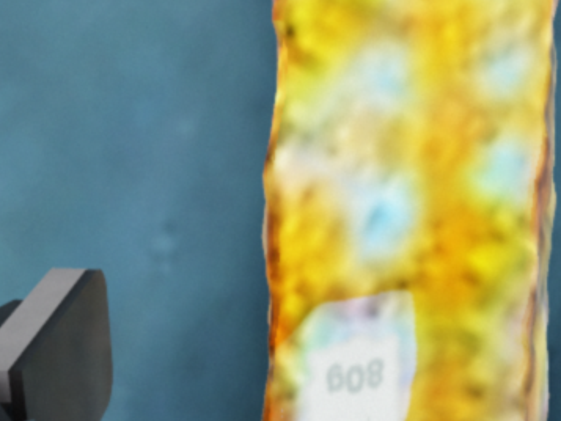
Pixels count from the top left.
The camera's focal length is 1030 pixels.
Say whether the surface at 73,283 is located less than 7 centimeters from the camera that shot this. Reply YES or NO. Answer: NO
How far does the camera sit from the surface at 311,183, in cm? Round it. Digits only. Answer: 18
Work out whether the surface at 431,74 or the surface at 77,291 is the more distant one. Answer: surface at 431,74
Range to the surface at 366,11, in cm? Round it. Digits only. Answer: 18
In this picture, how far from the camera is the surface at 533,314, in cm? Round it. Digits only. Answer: 18
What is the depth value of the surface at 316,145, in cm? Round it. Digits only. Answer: 18
